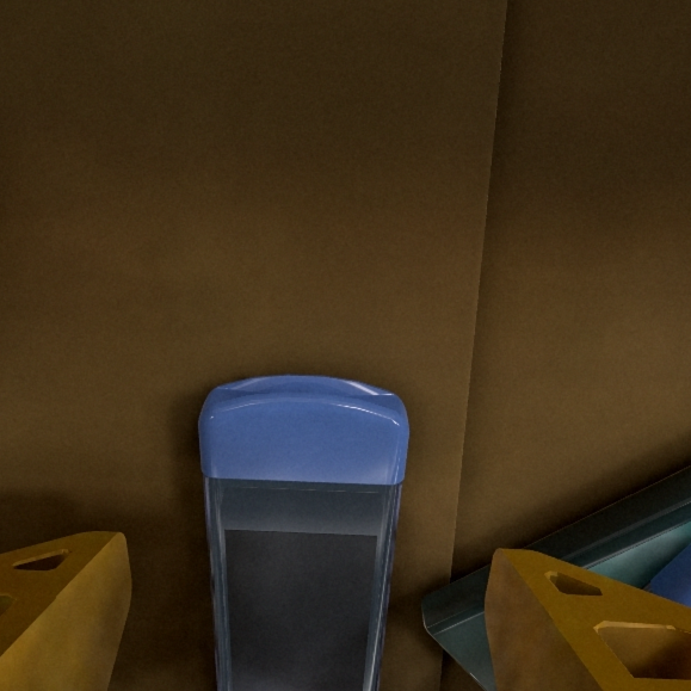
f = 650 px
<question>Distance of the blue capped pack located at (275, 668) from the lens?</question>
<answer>11.7cm</answer>
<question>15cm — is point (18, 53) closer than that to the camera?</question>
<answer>Yes</answer>
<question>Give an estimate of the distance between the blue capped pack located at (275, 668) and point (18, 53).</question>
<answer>10.6cm</answer>
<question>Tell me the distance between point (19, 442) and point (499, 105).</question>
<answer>8.9cm</answer>
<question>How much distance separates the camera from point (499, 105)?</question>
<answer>8.5cm</answer>
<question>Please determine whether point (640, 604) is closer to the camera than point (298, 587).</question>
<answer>Yes</answer>
